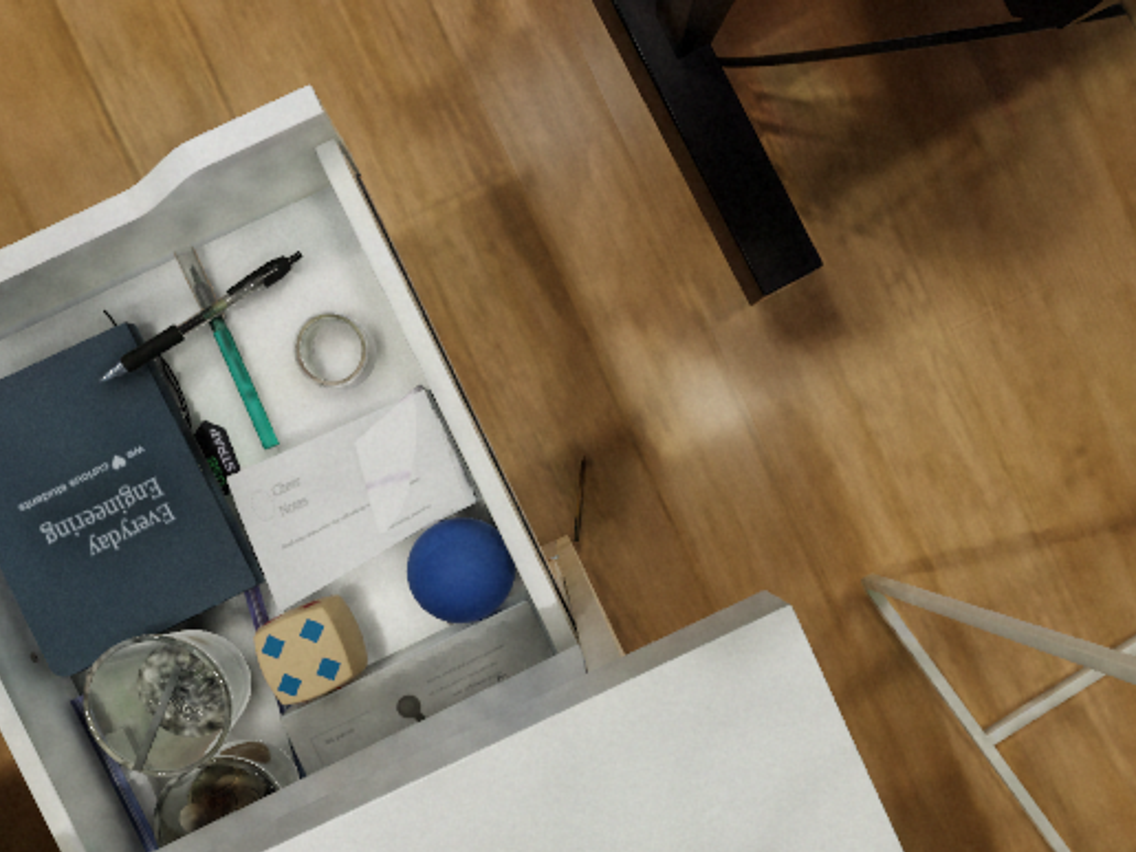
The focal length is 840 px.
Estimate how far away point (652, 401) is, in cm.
104.9
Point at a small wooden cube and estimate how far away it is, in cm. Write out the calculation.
Position in the image: (315, 668)
Edges: (264, 673), (358, 626)
Apparent span = sqrt((358 - 264)^2 + (673 - 626)^2) = 105 px
Actual span ≈ 6.1 cm
Depth = focal length * actual span / apparent span = 840 * 6.1 / 105 = 48.8 cm
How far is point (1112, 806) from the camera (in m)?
1.081
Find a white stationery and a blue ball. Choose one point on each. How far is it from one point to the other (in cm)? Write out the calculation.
White stationery: pixel (293, 549), depth ≈ 51.1 cm
Blue ball: pixel (472, 553), depth ≈ 48.4 cm
Offset in the image plane ≈ 11.2 cm
Depth offset = 51.1 - 48.4 = 2.7 cm
Straight-line distance = sqrt(offset in the image plane^2 + depth offset^2) = sqrt(11.2^2 + 2.7^2) = 11.5 cm
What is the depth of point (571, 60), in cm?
103.7
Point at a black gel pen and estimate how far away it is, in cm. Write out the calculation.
Position in the image: (265, 274)
Edges: (100, 382), (301, 253)
Apparent span = sqrt((301 - 100)^2 + (382 - 253)^2) = 239 px
Actual span ≈ 14.3 cm
Depth = focal length * actual span / apparent span = 840 * 14.3 / 239 = 50.3 cm
